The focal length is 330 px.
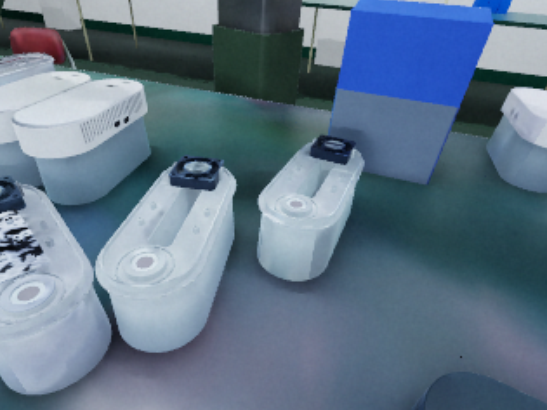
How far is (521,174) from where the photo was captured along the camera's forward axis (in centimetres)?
43.6

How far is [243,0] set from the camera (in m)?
0.623

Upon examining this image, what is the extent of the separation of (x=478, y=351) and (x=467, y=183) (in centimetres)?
26.7

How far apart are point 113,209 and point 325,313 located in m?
0.239

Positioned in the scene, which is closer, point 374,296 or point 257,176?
point 374,296

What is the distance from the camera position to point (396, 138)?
0.412 metres

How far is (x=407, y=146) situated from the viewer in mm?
414

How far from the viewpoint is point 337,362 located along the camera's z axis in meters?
0.222

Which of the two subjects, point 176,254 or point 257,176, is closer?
point 176,254

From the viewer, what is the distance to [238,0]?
0.629 metres

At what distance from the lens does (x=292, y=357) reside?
0.728ft

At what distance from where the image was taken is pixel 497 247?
1.107ft

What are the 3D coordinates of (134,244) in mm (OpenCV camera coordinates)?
(-91, 26, 213)

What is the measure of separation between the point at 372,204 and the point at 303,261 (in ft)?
0.513

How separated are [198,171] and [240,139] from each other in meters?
0.239

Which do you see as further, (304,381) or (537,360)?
(537,360)

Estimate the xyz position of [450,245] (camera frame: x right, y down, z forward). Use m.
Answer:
(0.175, 0.042, 0.334)

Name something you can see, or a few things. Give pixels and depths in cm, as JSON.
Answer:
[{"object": "translucent oblong housing", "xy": [6, 277], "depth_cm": 17.5}, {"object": "carton", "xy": [393, 131], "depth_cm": 40.9}]
